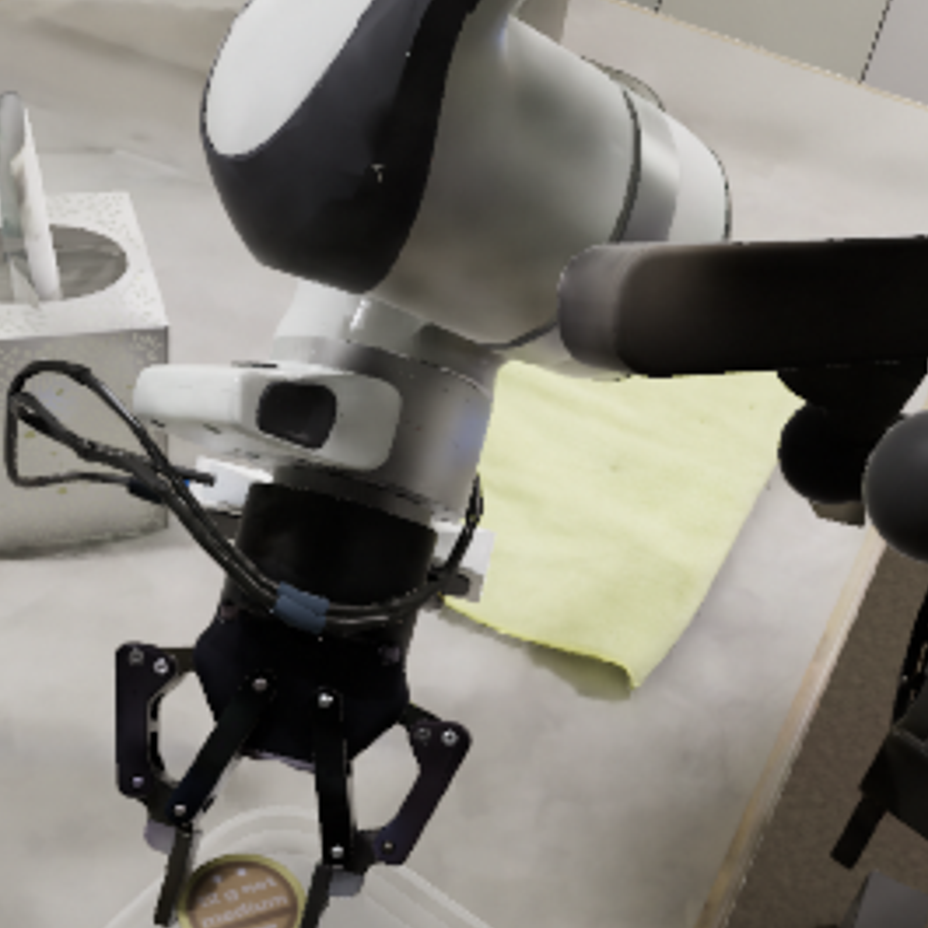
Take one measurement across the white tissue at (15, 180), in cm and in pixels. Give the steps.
Physical size ≈ 9.6 cm
Opposite edges: (1, 95), (38, 310)
Size in the image = √((38 − 1)² + (310 − 95)²) = 218 px
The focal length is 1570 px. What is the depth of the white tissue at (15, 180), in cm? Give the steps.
Depth = focal length × physical size ÷ size in the image = 1570 × 9.6 ÷ 218 = 69.1 cm
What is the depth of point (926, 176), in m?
1.174
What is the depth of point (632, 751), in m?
0.768
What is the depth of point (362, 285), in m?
0.484
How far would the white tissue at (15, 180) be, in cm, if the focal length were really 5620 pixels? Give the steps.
Depth = focal length × physical size ÷ size in the image = 5620 × 9.6 ÷ 218 = 247.5 cm
